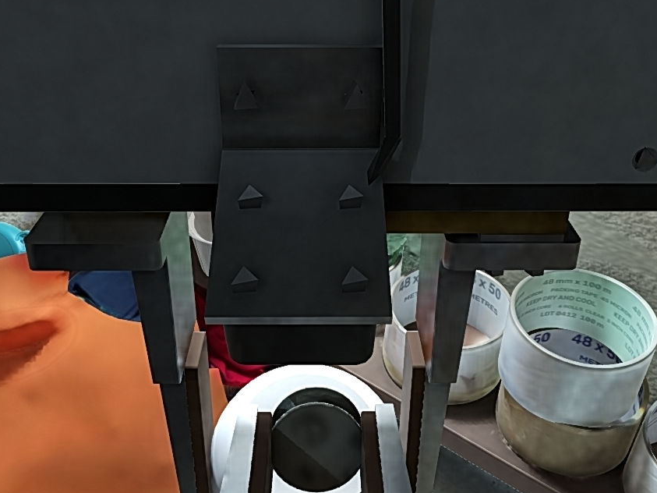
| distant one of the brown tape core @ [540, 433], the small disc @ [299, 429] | The brown tape core |
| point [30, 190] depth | 13.3 centimeters |
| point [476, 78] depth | 12.4 centimeters |
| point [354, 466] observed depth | 15.5 centimeters |
